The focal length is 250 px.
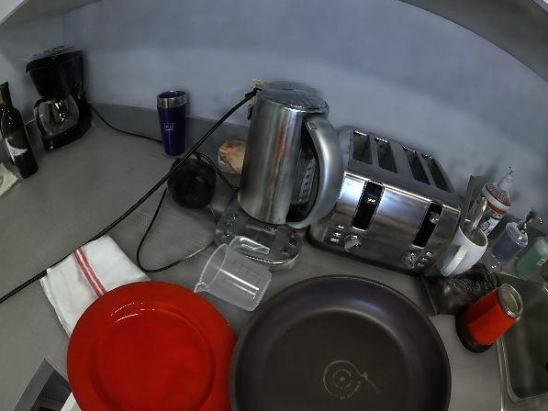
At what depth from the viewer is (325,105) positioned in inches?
14.90

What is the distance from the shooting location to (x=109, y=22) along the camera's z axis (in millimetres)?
523

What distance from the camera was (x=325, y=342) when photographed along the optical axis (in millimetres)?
328

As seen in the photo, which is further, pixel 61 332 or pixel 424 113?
pixel 424 113

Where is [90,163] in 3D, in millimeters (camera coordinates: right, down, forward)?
(-553, -124, 596)

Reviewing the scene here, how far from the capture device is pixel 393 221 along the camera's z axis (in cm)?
38.1

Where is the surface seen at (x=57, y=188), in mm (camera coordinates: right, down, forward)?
(-592, -44, 494)

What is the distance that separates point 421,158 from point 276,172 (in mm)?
327

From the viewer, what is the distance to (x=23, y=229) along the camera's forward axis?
37.0cm

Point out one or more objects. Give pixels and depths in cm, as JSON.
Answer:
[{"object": "clear plastic container", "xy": [244, 292], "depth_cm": 32.2}, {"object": "steel toaster", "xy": [381, 204], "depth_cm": 37.7}, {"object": "black coffee maker", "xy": [46, 69], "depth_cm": 46.1}, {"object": "steel electric kettle", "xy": [285, 177], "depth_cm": 40.9}, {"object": "white striped towel", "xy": [70, 292], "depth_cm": 29.4}]

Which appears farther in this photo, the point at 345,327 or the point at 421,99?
the point at 421,99

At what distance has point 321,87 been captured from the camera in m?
0.524

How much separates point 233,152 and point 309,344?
0.458 metres

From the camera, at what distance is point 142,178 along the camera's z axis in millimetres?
575

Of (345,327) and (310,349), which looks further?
(345,327)

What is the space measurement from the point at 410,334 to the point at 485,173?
487 millimetres

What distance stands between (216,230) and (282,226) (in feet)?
0.415

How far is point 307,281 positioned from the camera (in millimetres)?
351
